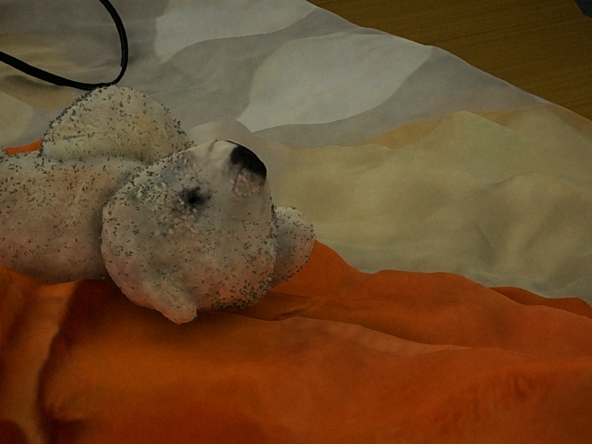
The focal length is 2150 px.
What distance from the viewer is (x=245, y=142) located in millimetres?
1077

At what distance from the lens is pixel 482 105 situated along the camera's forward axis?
46.22 inches

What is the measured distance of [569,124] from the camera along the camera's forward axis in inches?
45.11

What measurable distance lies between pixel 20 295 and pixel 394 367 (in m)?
0.14

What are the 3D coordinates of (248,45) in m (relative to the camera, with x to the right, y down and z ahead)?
(-0.028, -0.103, 1.258)

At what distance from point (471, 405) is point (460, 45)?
2.59 meters

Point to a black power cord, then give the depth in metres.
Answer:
[30, 69], 1.197 metres

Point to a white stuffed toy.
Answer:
(85, 222)

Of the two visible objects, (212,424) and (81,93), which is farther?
(81,93)

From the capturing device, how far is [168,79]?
123.9 cm

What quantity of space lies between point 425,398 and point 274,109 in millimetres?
470

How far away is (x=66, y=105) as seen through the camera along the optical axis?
1198 millimetres

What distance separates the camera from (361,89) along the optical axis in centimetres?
120.1

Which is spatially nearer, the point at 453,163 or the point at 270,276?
the point at 270,276

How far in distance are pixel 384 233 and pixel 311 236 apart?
172mm

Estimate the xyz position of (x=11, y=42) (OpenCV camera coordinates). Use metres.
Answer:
(-0.172, -0.109, 1.299)

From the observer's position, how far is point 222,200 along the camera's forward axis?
2.598 ft

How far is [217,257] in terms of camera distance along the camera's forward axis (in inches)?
31.15
